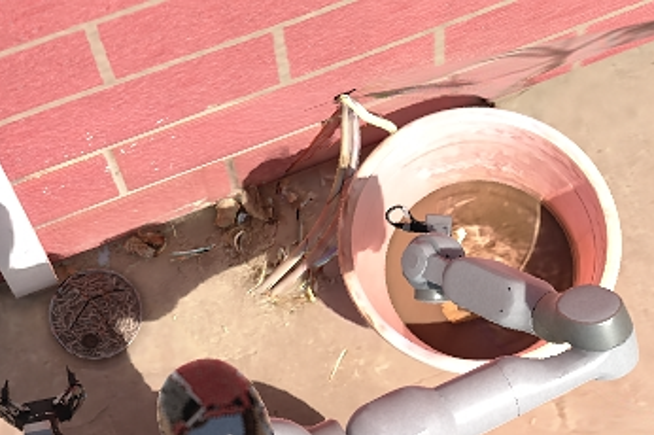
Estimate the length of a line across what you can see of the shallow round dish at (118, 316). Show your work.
Actual size: about 15.9 cm
Opposite edges: (49, 313), (141, 313)
Apparent size = 141 - 49 = 92 px
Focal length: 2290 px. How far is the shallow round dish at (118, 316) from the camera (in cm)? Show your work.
Depth = focal length * actual size / apparent size = 2290 * 15.9 / 92 = 395.8 cm
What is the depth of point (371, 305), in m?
3.815
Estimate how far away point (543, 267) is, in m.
4.023
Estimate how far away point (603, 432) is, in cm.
396.0
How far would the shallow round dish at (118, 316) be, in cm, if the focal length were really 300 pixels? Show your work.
Depth = focal length * actual size / apparent size = 300 * 15.9 / 92 = 51.8 cm
